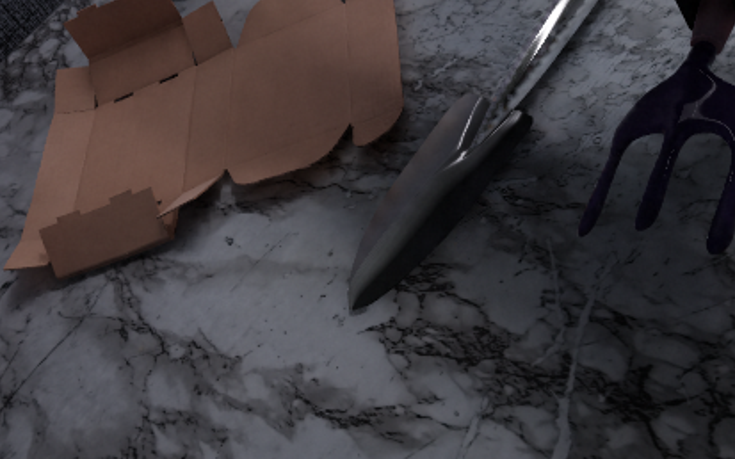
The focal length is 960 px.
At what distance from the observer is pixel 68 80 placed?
0.835 meters

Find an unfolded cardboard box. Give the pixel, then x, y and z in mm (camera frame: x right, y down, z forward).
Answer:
[260,98], at (-80, -99, 720)

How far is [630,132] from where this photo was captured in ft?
1.512

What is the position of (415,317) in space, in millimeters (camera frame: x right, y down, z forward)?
(27, 49, 543)

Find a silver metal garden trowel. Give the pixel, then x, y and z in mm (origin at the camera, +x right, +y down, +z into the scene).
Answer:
(392,232), at (15, 1, 570)

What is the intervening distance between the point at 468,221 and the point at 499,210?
0.75 inches

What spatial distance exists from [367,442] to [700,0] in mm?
286

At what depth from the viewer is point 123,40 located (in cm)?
81.8

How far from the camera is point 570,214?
1.764ft

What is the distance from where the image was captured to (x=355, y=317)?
56.3 centimetres

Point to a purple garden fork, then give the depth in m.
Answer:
(710, 102), 0.441 m

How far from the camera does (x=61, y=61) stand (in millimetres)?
907

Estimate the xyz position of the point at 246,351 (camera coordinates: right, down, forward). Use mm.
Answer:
(-73, 73, 584)

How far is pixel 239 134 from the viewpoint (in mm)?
705

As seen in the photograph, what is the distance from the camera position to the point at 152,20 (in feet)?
2.645
